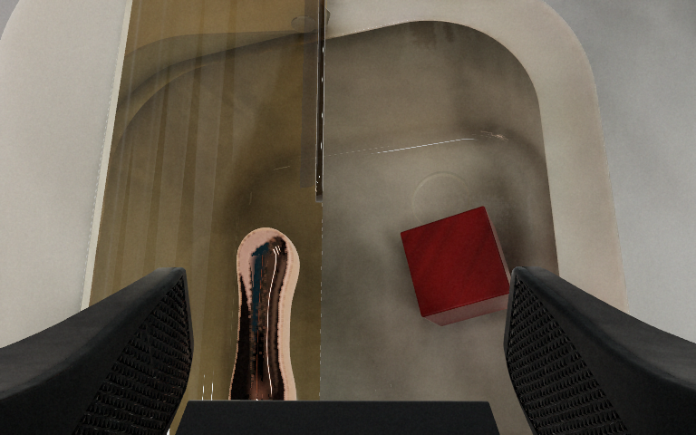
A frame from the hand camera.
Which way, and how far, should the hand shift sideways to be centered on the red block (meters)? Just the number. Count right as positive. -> 0.056
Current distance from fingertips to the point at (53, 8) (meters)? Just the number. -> 0.125
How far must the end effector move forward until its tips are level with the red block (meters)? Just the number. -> 0.177
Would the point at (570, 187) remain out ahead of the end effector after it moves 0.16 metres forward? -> no
